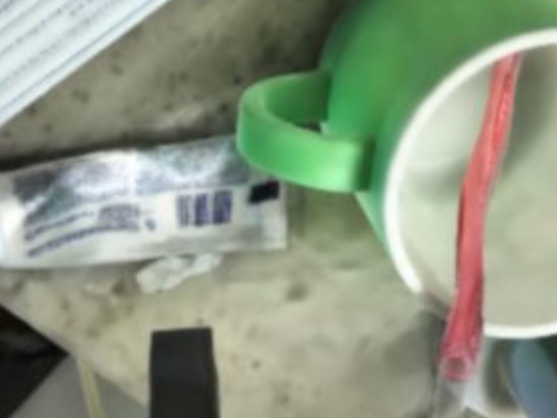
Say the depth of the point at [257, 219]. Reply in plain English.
Estimated at 41.8 cm.

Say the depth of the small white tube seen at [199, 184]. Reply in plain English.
Estimated at 40.5 cm.

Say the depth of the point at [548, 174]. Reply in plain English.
Estimated at 40.6 cm.

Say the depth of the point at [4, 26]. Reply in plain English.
Estimated at 35.6 cm.

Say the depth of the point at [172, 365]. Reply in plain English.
Estimated at 16.1 cm.

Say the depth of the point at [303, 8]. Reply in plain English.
Estimated at 40.2 cm.

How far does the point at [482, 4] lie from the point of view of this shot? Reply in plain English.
The camera is 35.0 cm from the point at [482, 4].

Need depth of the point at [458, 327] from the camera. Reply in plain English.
I'd say 32.8 cm.

